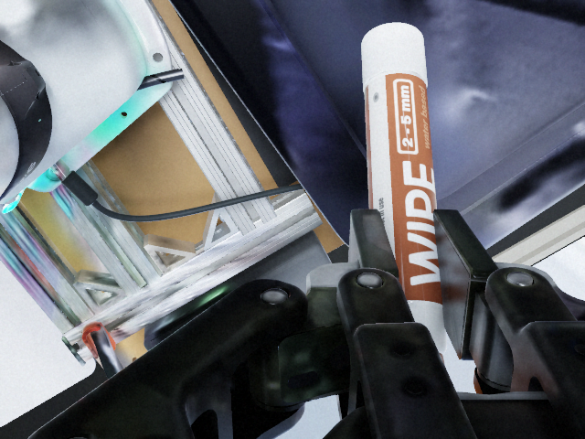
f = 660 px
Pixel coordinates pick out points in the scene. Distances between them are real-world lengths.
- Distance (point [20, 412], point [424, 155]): 69.0 centimetres.
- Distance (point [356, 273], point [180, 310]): 55.3 centimetres.
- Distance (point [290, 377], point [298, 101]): 30.1 centimetres.
